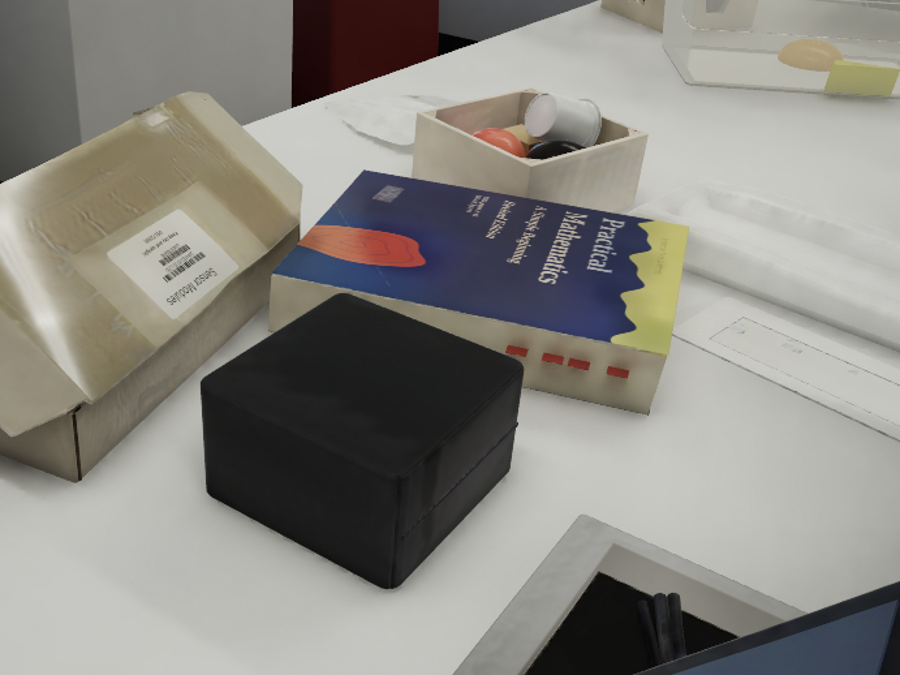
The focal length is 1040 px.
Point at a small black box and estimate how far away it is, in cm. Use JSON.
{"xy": [347, 448], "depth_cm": 45.0}
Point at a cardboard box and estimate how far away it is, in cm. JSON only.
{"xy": [0, 335], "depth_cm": 49.4}
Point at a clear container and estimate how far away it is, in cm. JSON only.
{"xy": [792, 9], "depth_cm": 105.8}
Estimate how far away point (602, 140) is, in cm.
85.2
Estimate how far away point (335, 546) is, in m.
0.478
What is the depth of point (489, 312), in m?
0.605
